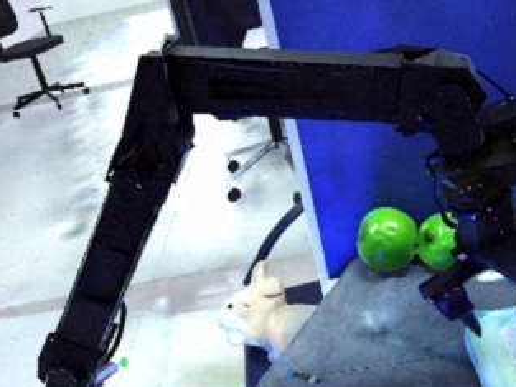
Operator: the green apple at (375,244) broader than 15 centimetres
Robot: nope
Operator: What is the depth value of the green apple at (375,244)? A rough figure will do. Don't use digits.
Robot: eighty-nine centimetres
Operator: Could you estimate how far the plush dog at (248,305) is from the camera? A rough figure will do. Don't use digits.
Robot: one hundred thirty-three centimetres
